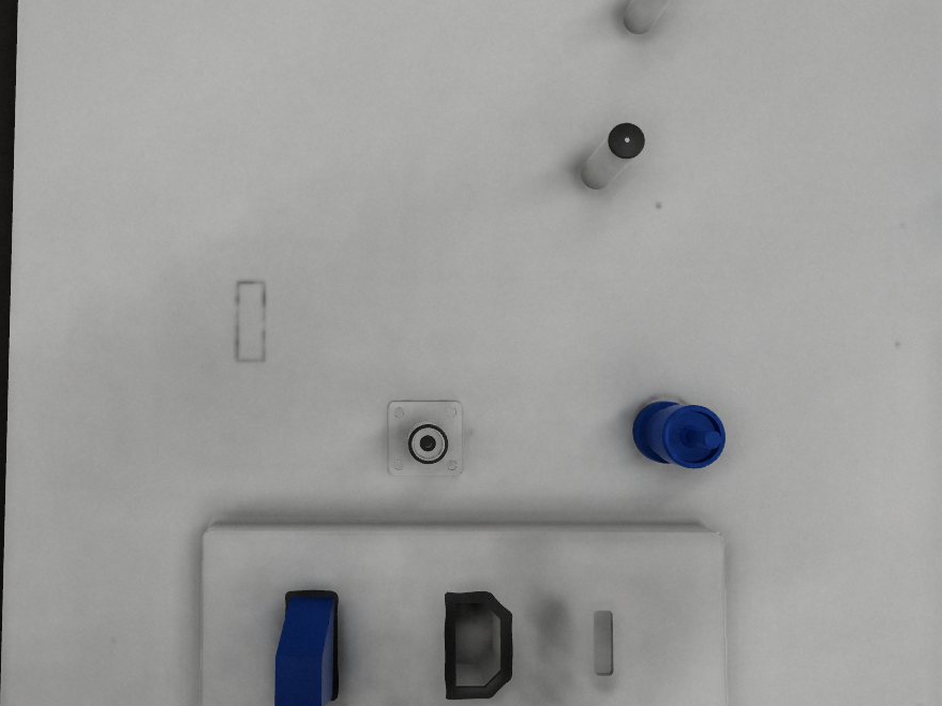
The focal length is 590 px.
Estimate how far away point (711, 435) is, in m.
0.118
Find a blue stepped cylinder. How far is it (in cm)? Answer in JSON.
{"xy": [691, 438], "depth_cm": 12.3}
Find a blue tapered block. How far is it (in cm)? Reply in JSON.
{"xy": [311, 667], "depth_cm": 11.3}
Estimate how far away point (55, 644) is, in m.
0.140
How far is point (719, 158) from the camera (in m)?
0.142
